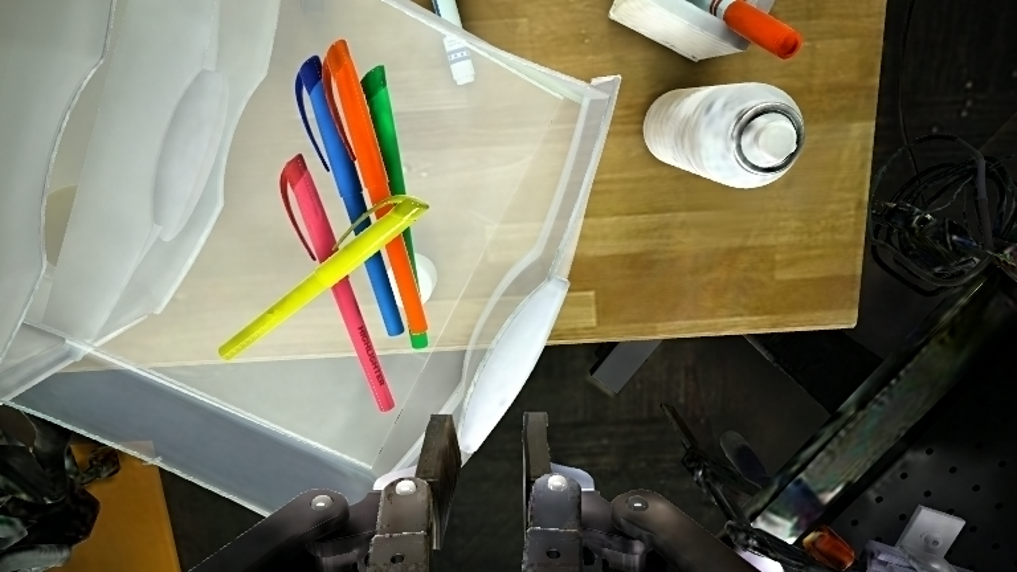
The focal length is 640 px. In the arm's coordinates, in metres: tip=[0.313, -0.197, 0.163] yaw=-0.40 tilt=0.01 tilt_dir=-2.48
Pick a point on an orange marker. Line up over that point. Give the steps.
Orange marker: pixel (403, 268)
Where the gripper would land: (497, 362)
Gap right in the picture ≈ -0.046 m
Gap up in the picture ≈ 0.029 m
Picture right, in the arm's axes = (cos(yaw), sin(yaw)) = (cos(-0.40), sin(-0.40)) = (0.921, -0.389)
Picture up, in the arm's axes = (-sin(yaw), cos(yaw)) = (0.389, 0.921)
Move = gap right × picture right + gap up × picture up = -0.046 × (0.921, -0.389) + 0.029 × (0.389, 0.921) = (-0.031, 0.045) m
Target = tip + move = (0.313, -0.197) + (-0.031, 0.045) = (0.282, -0.152) m
Distance to move = √((-0.031)² + 0.045²) = 0.055 m
Lined up already (within 0.02 m)? 0.055 ≥ 0.02, so no
